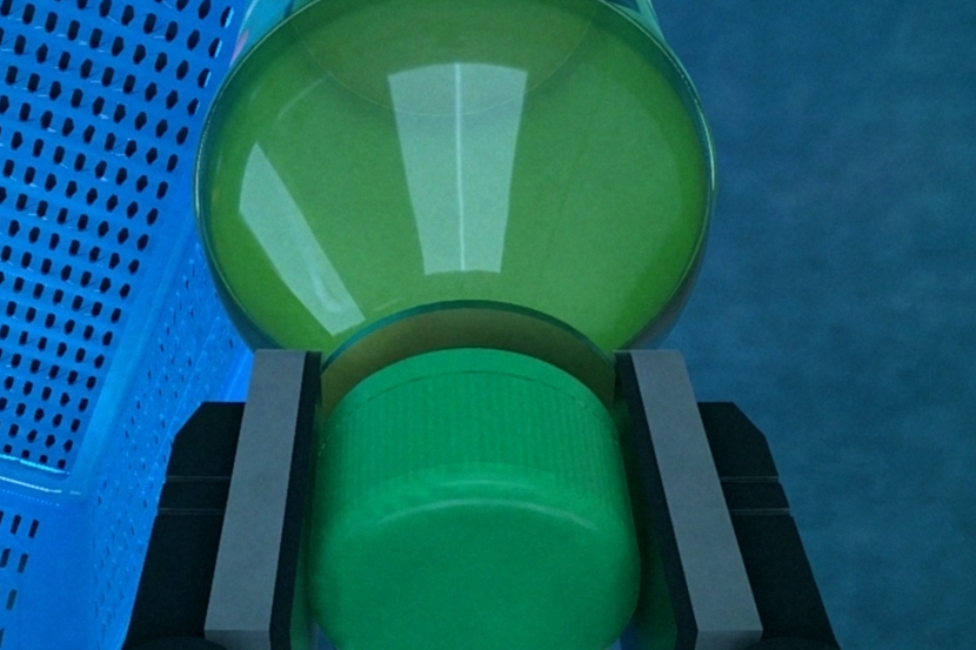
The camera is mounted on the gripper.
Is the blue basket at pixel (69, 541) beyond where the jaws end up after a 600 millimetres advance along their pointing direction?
no
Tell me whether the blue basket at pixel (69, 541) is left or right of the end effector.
left
